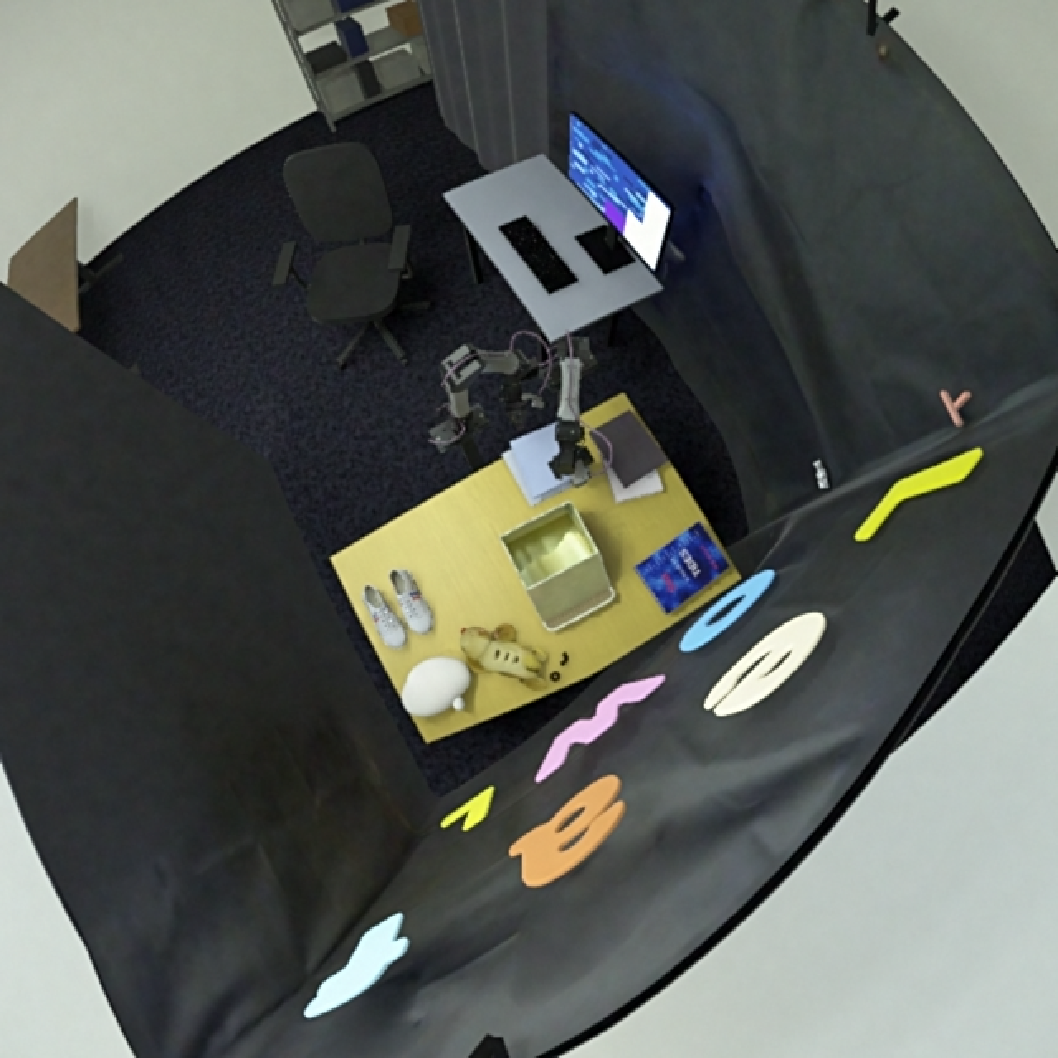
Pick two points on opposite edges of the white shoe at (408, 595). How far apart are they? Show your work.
Real size: about 24.3 cm
Edge pixels: (396, 570), (427, 632)
Size in pixels = sqrt((427 - 396)^2 + (632 - 570)^2) = 69 px
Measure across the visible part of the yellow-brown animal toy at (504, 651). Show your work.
Real size: about 27.6 cm
Edge pixels: (459, 638), (540, 663)
Size in pixels = sqrt((540 - 459)^2 + (663 - 638)^2) = 85 px
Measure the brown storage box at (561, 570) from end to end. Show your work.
Real size: about 36.6 cm
Edge pixels: (535, 517), (584, 616)
Size in pixels = sqrt((584 - 535)^2 + (616 - 517)^2) = 110 px
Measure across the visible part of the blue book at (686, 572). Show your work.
Real size: about 19.2 cm
Edge pixels: (666, 545), (699, 591)
Size in pixels = sqrt((699 - 666)^2 + (591 - 545)^2) = 57 px
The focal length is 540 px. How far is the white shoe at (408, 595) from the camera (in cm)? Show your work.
Depth = focal length * real size / size in pixels = 540 * 24.3 / 69 = 190.2 cm
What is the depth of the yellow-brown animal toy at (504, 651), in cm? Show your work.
Depth = focal length * real size / size in pixels = 540 * 27.6 / 85 = 175.3 cm
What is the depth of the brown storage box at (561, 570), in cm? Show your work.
Depth = focal length * real size / size in pixels = 540 * 36.6 / 110 = 179.7 cm
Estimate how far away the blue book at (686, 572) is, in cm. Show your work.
Depth = focal length * real size / size in pixels = 540 * 19.2 / 57 = 181.9 cm
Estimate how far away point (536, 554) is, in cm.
184.0
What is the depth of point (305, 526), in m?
2.662
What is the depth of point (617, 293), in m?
2.016
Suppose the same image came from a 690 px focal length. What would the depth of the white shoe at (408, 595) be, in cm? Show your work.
Depth = focal length * real size / size in pixels = 690 * 24.3 / 69 = 243.0 cm
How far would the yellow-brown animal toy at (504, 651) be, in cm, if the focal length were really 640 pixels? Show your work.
Depth = focal length * real size / size in pixels = 640 * 27.6 / 85 = 207.8 cm
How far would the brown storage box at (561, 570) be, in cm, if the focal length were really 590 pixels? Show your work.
Depth = focal length * real size / size in pixels = 590 * 36.6 / 110 = 196.3 cm
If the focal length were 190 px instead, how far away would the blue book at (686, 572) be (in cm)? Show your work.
Depth = focal length * real size / size in pixels = 190 * 19.2 / 57 = 64.0 cm
